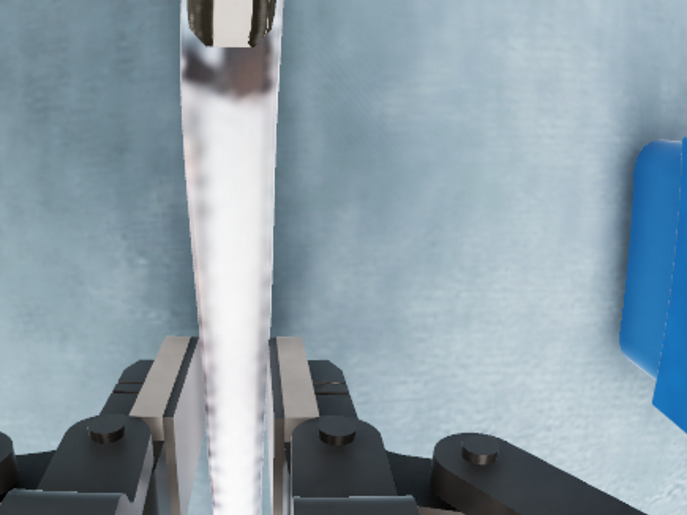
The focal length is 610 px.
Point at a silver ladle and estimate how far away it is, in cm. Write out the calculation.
Location: (215, 98)
Endpoints: (185, 160), (274, 161)
Size in the image = sqrt((274 - 185)^2 + (161 - 160)^2) = 89 px
Actual size: about 1.6 cm
Depth = focal length * actual size / size in the image = 610 * 1.6 / 89 = 11.0 cm
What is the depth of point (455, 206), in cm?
13.0
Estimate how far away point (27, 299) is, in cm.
13.8
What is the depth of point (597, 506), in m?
0.06
